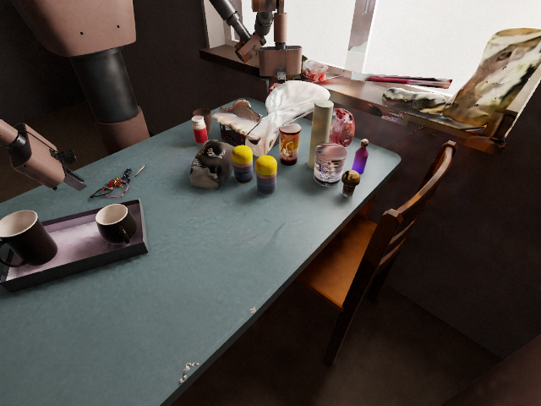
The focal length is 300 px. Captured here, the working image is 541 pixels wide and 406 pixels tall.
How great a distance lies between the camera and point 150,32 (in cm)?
183.3

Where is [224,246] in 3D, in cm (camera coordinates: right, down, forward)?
(-11.5, 10.9, 74.4)

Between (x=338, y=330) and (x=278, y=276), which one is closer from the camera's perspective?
(x=278, y=276)

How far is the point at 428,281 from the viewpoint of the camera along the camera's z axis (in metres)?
1.305

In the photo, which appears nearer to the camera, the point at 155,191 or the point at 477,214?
the point at 155,191

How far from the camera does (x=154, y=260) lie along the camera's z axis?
712 millimetres

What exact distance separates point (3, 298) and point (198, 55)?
55.72 inches

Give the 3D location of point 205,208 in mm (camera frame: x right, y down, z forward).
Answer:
(-184, 16, 846)

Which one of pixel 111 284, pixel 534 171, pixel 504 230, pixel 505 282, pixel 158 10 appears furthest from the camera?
pixel 158 10

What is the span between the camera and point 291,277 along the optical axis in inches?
27.20

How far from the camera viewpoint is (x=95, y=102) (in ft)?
3.355

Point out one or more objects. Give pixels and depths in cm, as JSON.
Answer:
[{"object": "tall mottled slab", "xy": [521, 44], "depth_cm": 74.5}, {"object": "white curved sheet", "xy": [290, 101], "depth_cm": 98.8}, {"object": "black soft package", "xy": [210, 174], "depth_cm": 87.4}, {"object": "tall black mug", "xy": [30, 234], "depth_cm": 64.3}, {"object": "yellow lidded jar", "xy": [244, 177], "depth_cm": 91.0}, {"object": "wooden chair", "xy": [351, 256], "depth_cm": 107.9}]

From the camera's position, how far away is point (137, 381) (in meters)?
0.521

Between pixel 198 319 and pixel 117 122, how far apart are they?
0.815 metres

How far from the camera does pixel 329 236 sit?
774 mm

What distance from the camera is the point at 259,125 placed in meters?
1.001

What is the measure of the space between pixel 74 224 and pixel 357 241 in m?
0.922

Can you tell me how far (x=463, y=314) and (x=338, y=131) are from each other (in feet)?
3.142
